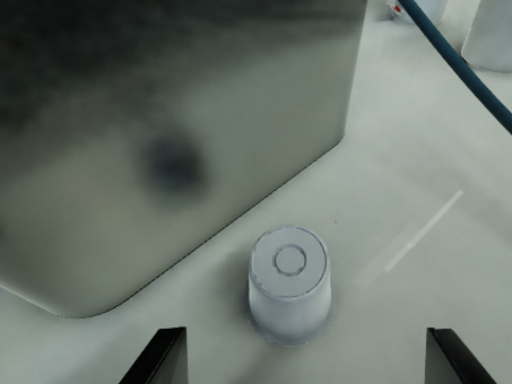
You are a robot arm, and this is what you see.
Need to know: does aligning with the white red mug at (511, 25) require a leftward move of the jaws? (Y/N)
N.
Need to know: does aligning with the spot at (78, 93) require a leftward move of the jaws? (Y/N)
Y.
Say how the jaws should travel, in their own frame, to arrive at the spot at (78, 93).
Left by 6.9 cm; up by 7.7 cm; forward by 0.6 cm.
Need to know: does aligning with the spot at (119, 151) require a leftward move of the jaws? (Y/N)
Y.
